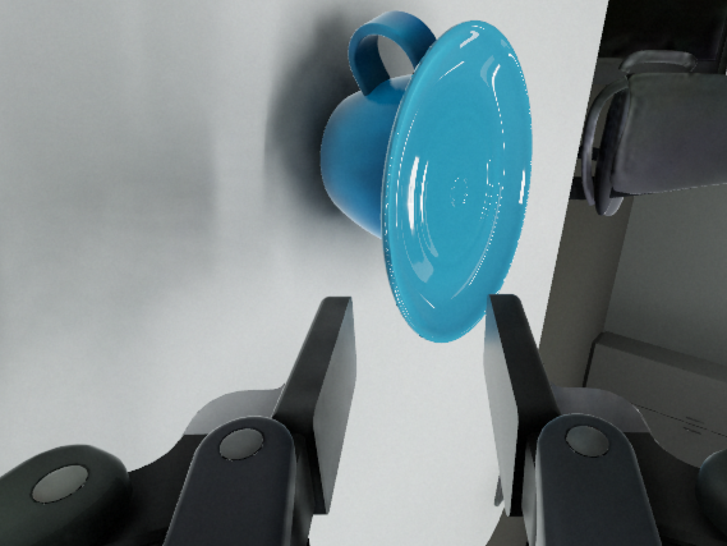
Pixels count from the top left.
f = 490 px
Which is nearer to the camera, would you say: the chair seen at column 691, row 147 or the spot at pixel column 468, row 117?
I'd say the spot at pixel column 468, row 117.
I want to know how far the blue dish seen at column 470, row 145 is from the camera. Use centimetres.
About 15.9cm.
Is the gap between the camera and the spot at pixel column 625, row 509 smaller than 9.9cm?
Yep.
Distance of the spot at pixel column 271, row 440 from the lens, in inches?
About 2.5in from the camera.
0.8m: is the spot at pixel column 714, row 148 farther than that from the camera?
Yep.
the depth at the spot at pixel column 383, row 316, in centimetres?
That's 22.2cm.
